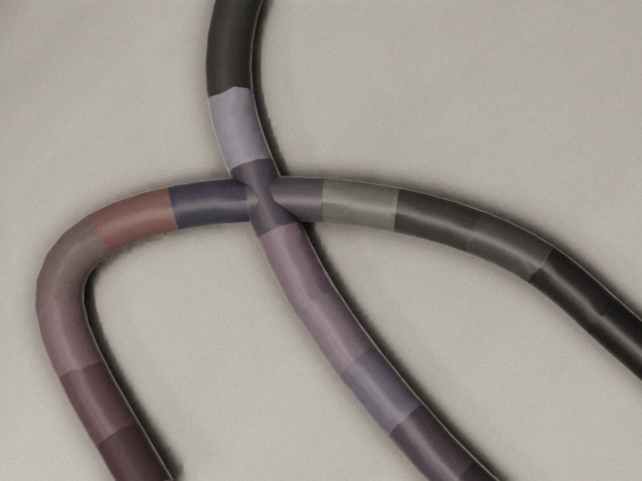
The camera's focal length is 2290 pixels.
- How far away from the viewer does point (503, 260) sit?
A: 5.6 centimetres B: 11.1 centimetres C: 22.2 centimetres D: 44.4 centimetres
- D
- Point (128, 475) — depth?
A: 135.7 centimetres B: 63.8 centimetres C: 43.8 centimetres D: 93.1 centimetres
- C
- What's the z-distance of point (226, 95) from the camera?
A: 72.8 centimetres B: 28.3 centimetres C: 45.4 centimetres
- C
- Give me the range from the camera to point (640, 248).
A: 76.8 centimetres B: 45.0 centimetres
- B
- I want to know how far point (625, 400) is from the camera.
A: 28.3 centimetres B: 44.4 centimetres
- B
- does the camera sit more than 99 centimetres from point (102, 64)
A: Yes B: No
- B
